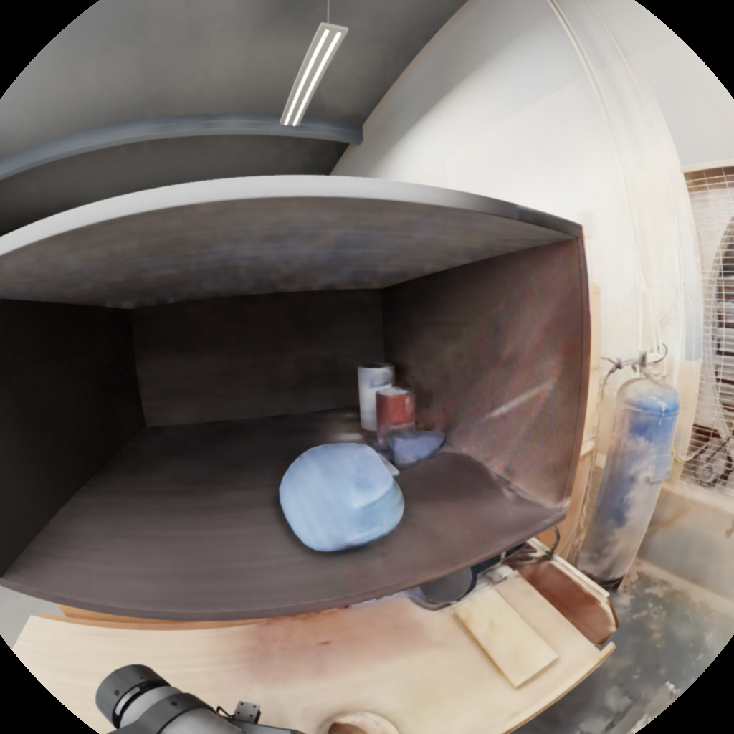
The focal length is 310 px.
Tell me the distance from the camera to the light blue rounded container at (334, 491). I need it in mm. Answer in a sentence.
It's roughly 286 mm from the lens.
Which is closer to where the photo was taken from, the small blue-grey container at (404, 454) or the blue-grey gas cylinder at (624, 499)? Tell me briefly.
The small blue-grey container, it seems.
Which is nearer in depth, pixel (360, 524) or the pale wooden board at (493, 626)? Tell me briefly.
Going with pixel (360, 524).
I'd like the distance from the camera to pixel (117, 477). I need it in mm. Answer in a sentence.
I'd say 356 mm.
Between the pale wooden board at (493, 626) and the small blue-grey container at (404, 454), what's the distance (mm)? Tell me briefly.
Best guess: 393 mm.
What's the length of the vector from the light blue rounded container at (334, 491) to pixel (368, 316) (mm)? Answer in a sentence.
I get 495 mm.
What's the camera's distance to pixel (350, 278) (mm)? Answer in a sentence.
It's 517 mm away.
